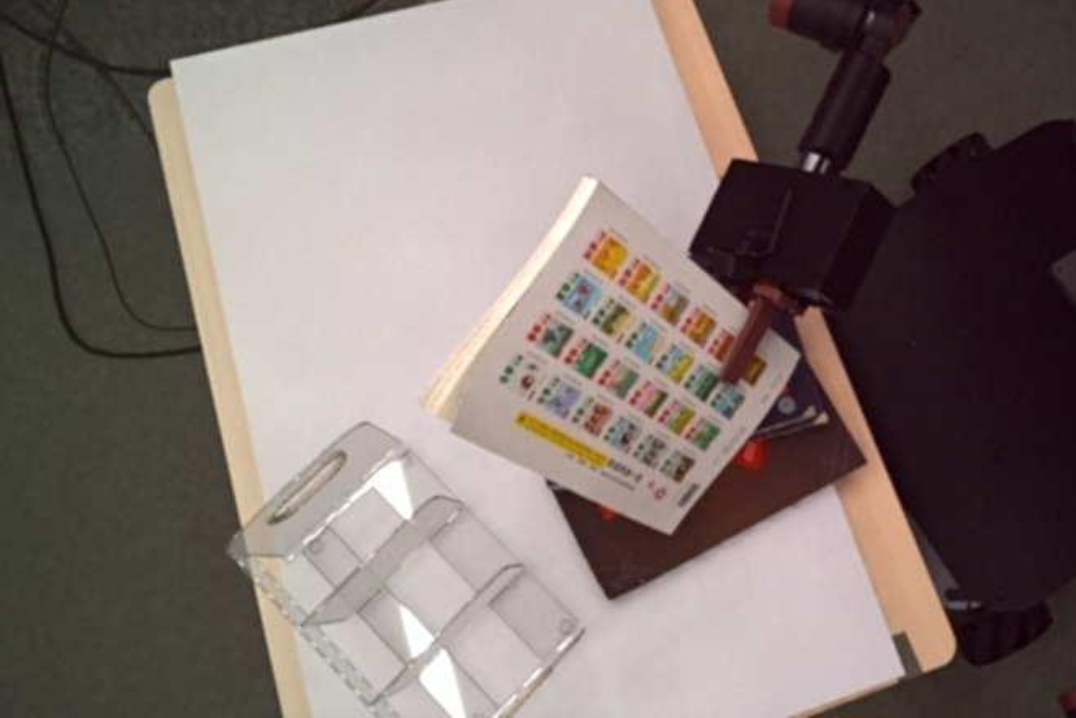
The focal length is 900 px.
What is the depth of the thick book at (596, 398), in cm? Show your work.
Real size ≈ 18.5 cm
Endpoints: (539, 475), (698, 265)
Size in pixels = √((698 - 539)² + (475 - 265)²) = 263 px
Depth = focal length × real size / size in pixels = 900 × 18.5 / 263 = 63.3 cm
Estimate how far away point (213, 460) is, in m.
1.492
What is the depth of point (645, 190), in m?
0.911
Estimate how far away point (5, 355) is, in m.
1.531
